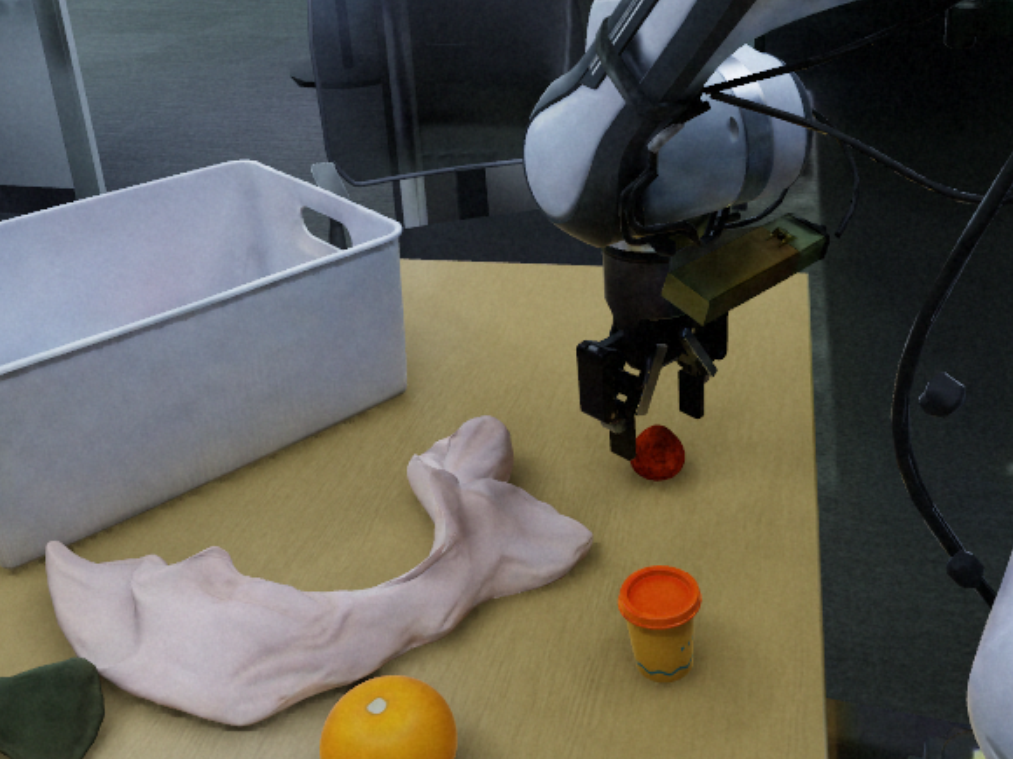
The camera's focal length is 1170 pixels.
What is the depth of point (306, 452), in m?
0.972
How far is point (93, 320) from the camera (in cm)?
109.2
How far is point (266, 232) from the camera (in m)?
1.180
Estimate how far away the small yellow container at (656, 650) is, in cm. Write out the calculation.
True span ≈ 3.7 cm
Edge pixels: (634, 651), (693, 649)
Span in the image = √((693 - 634)² + (651 - 649)²) = 59 px
Distance from the camera = focal length × true span / span in the image = 1170 × 3.7 / 59 = 73.4 cm
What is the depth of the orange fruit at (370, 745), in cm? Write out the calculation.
True span ≈ 7.3 cm
Edge pixels: (319, 745), (457, 745)
Span in the image = 457 - 319 = 138 px
Distance from the camera = focal length × true span / span in the image = 1170 × 7.3 / 138 = 61.9 cm
